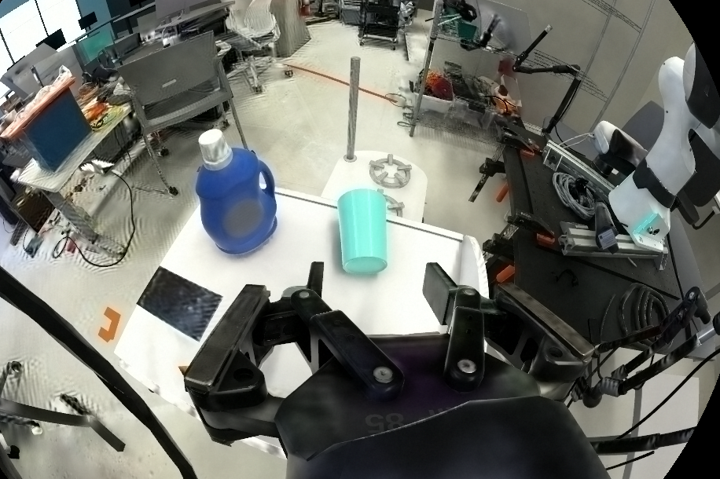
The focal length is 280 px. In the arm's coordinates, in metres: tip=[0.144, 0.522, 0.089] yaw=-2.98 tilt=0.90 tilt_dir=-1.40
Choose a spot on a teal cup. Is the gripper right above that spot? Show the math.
Teal cup: pixel (356, 253)
Where the gripper would land: (361, 313)
Error right in the picture ≈ -0.006 m
Error up in the picture ≈ 0.040 m
Picture right, in the arm's axes = (cos(yaw), sin(yaw)) = (cos(-2.98), sin(-2.98)) = (-0.987, -0.161)
Picture up, in the arm's axes = (-sin(yaw), cos(yaw)) = (0.161, -0.987)
Move = error right · picture right + error up · picture up = -0.006 · (-0.987, -0.161) + 0.040 · (0.161, -0.987) = (0.012, -0.039) m
New position = tip + move = (0.144, 0.522) + (0.012, -0.039) = (0.156, 0.483) m
Length of the move = √(0.012² + (-0.039)²) = 0.041 m
Lined up (within 0.02 m)? 0.041 ≥ 0.02, so no
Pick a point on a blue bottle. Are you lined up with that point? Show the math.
Blue bottle: pixel (236, 195)
Where the gripper would land: (361, 313)
Error right in the picture ≈ -0.101 m
Error up in the picture ≈ 0.066 m
Picture right, in the arm's axes = (cos(yaw), sin(yaw)) = (cos(-2.98), sin(-2.98)) = (-0.987, -0.161)
Picture up, in the arm's axes = (-sin(yaw), cos(yaw)) = (0.161, -0.987)
Move = error right · picture right + error up · picture up = -0.101 · (-0.987, -0.161) + 0.066 · (0.161, -0.987) = (0.110, -0.049) m
New position = tip + move = (0.144, 0.522) + (0.110, -0.049) = (0.254, 0.473) m
Length of the move = √(0.110² + (-0.049)²) = 0.120 m
Lined up (within 0.02 m)? 0.120 ≥ 0.02, so no
